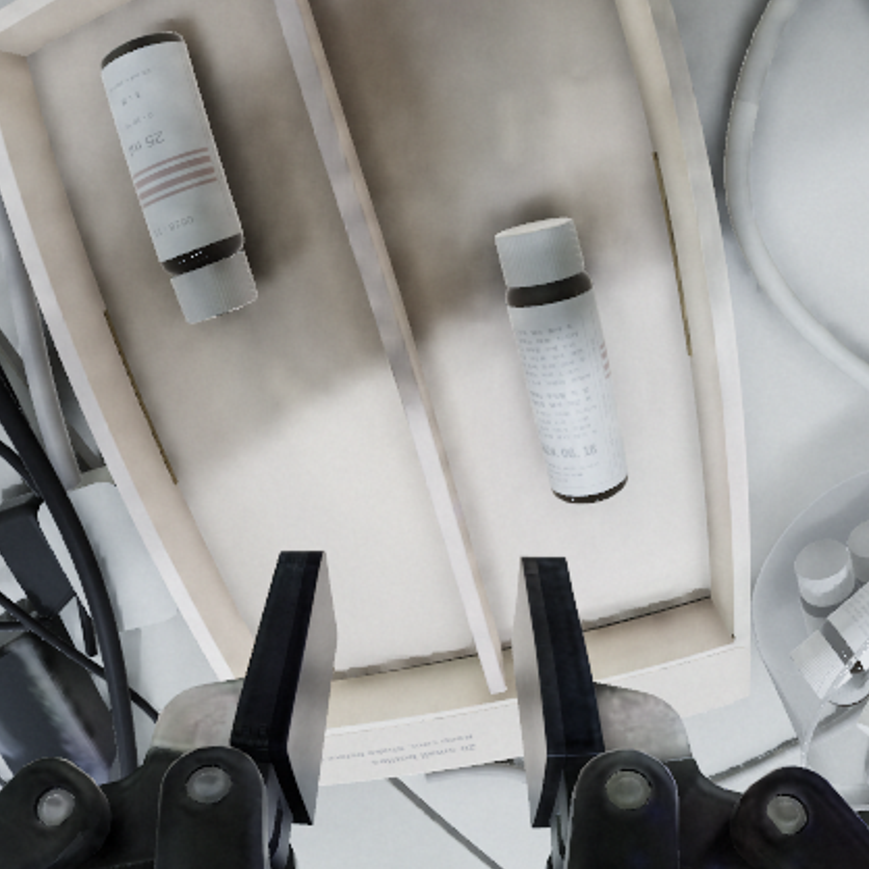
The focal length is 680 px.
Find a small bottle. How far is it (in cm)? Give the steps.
Pixel: (556, 393)
Edge pixels: (530, 400), (612, 381)
Apparent size = √((612 − 530)² + (400 − 381)²) = 84 px
Physical size ≈ 2.3 cm
Distance from the camera = focal length × physical size / apparent size = 680 × 2.3 / 84 = 18.6 cm
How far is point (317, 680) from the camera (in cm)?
9.4
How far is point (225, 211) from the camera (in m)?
0.160
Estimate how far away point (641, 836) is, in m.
0.061
